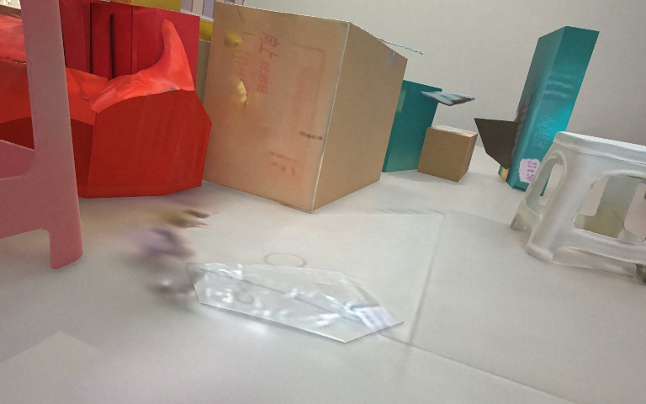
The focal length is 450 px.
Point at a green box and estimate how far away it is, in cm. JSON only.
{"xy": [559, 94], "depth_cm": 174.0}
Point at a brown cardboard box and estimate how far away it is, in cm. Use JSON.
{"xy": [294, 120], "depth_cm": 99.0}
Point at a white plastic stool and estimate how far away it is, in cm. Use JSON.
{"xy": [598, 154], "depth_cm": 97.7}
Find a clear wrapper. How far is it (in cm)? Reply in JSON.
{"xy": [301, 309], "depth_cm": 59.3}
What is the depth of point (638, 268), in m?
0.989
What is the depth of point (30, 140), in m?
0.803
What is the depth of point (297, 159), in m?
1.006
